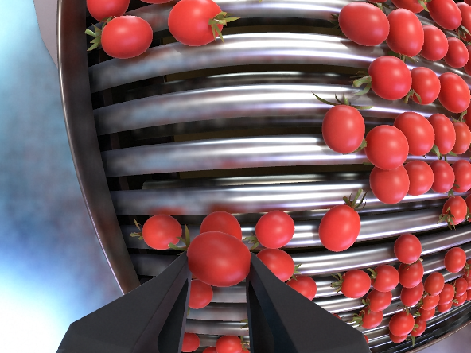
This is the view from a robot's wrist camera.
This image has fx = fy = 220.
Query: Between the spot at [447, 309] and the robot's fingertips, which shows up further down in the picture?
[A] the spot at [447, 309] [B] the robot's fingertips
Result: A
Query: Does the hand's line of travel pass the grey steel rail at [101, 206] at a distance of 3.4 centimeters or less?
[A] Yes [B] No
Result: B
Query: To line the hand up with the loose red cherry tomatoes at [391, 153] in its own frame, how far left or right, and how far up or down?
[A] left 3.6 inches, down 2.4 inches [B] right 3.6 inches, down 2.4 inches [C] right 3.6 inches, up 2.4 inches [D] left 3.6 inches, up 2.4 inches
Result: C
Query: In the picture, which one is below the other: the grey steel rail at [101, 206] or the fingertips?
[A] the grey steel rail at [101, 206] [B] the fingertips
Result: B
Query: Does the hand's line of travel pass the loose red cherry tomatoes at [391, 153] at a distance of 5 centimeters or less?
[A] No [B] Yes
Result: A
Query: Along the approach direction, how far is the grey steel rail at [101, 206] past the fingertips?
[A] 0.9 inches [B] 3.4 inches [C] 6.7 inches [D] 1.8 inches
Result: A
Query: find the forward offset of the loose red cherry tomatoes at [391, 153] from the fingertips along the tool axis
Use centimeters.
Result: 0.6 centimeters
